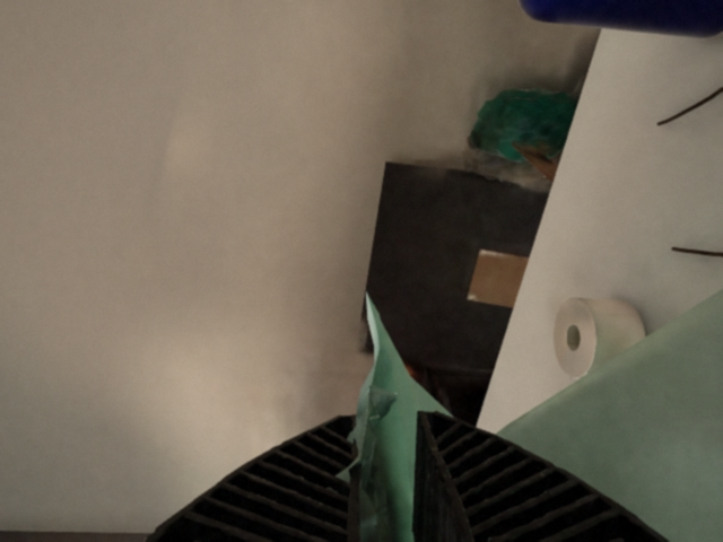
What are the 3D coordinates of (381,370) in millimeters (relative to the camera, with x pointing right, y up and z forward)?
(5, -23, 108)

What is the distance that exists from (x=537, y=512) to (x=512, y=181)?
66.25 inches

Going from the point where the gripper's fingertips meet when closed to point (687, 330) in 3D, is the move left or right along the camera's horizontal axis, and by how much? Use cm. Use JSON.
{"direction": "right", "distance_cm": 13.4}

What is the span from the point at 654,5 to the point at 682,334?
0.941 ft

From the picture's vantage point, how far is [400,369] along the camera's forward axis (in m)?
0.238

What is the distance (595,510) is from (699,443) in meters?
0.170

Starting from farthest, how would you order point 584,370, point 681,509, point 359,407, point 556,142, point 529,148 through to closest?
point 556,142 > point 529,148 > point 584,370 > point 681,509 > point 359,407

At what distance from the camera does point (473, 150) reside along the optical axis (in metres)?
1.574

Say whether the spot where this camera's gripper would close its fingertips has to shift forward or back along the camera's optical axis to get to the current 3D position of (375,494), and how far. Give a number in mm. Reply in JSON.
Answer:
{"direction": "back", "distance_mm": 18}

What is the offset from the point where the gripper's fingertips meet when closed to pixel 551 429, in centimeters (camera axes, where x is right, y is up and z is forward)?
(10.8, -5.3, 18.5)

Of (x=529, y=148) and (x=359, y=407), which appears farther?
(x=529, y=148)

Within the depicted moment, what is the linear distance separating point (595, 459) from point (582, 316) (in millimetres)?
250

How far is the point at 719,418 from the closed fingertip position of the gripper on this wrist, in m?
0.163

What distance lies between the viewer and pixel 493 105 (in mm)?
1446

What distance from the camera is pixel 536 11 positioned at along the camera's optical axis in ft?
1.213

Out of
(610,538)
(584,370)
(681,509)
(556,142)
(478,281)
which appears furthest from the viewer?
(478,281)

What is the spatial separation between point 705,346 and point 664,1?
0.297 metres

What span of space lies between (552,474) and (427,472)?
20 millimetres

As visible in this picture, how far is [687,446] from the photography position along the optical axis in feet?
0.651

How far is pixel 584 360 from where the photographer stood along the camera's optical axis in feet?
1.515

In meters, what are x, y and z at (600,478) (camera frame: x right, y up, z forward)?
(0.123, -0.106, 0.242)

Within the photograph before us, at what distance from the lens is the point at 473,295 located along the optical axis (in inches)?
71.56

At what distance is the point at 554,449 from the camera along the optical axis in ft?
0.913

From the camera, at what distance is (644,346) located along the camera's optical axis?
0.734ft

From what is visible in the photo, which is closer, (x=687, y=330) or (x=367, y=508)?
(x=367, y=508)

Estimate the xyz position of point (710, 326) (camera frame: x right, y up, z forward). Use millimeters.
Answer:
(142, -23, 193)

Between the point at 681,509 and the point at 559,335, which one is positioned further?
the point at 559,335
